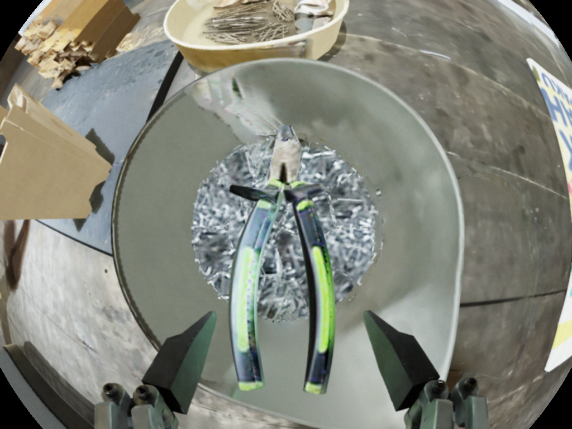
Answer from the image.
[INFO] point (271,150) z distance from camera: 20 centimetres
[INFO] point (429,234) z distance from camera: 13 centimetres
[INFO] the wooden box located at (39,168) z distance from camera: 12 centimetres
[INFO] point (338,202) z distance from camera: 19 centimetres
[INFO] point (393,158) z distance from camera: 15 centimetres
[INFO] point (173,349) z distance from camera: 7 centimetres
